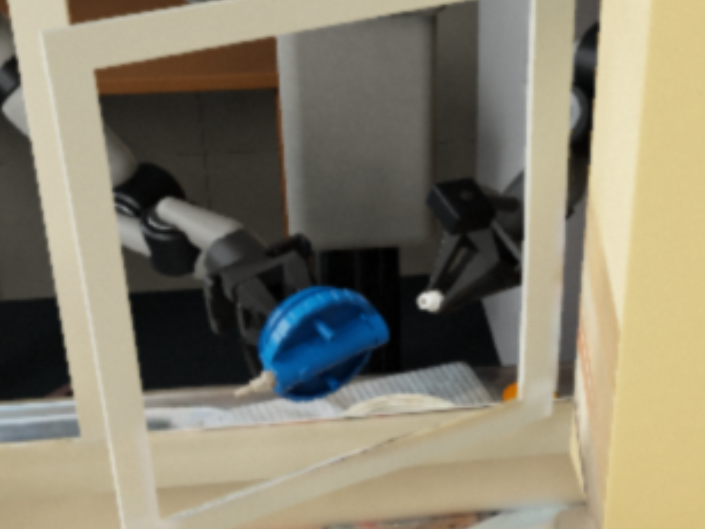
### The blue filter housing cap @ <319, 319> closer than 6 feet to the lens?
Yes

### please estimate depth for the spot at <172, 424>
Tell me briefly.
The depth at the spot at <172, 424> is 4.6 feet.

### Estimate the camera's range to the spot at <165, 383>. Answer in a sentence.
Relative to the camera, the spot at <165, 383> sits at a depth of 10.1 feet.

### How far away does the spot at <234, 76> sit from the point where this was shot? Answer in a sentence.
The range from the camera to the spot at <234, 76> is 8.5 feet.

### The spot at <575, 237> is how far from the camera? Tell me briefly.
The spot at <575, 237> sits 8.9 feet from the camera.

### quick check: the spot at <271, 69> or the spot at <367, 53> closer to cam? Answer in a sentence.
The spot at <271, 69> and the spot at <367, 53> differ in depth, and the closer of them is the spot at <367, 53>.

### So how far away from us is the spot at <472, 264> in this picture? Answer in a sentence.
By my estimate, the spot at <472, 264> is 3.9 feet from the camera.

